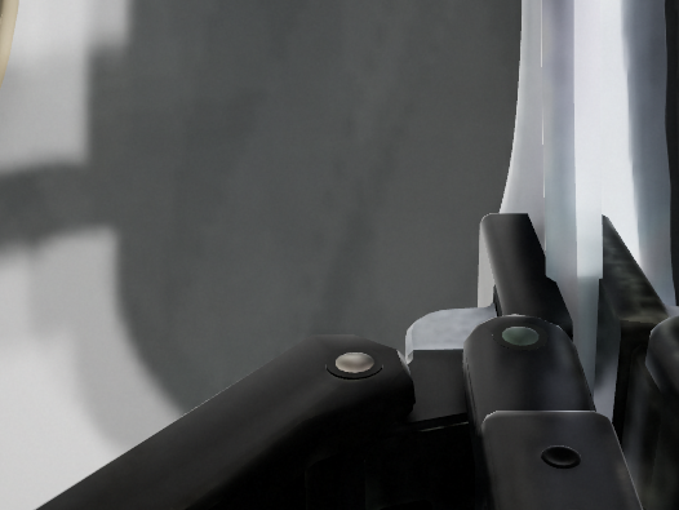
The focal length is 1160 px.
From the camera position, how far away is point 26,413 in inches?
8.44

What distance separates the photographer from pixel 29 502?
22.2 cm

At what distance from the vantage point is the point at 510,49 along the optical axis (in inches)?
9.57

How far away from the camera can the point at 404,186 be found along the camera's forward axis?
0.241 m

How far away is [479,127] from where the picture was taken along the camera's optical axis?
24.6 centimetres

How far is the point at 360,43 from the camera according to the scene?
0.223 meters

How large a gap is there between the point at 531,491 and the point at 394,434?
0.028 meters

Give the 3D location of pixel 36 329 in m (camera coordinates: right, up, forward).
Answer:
(-0.055, -0.013, 0.209)

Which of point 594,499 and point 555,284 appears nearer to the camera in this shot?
point 594,499

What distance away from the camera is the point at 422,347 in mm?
137

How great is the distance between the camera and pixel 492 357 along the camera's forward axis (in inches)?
4.81

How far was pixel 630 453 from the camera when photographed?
137 millimetres

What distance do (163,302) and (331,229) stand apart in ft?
0.124

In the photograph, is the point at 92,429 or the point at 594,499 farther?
the point at 92,429

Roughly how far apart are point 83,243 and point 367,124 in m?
0.061

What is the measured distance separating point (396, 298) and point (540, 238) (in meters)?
0.086

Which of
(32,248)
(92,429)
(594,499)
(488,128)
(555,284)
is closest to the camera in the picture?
(594,499)

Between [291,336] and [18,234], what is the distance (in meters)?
0.064

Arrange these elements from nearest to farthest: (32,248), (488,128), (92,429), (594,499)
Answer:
(594,499) < (32,248) < (92,429) < (488,128)

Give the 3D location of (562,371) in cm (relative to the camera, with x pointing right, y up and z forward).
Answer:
(2.3, -1.2, 11.9)

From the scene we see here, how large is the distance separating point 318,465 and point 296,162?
0.363ft

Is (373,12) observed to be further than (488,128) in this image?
No

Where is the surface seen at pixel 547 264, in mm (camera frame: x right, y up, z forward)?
(26, -1, 147)
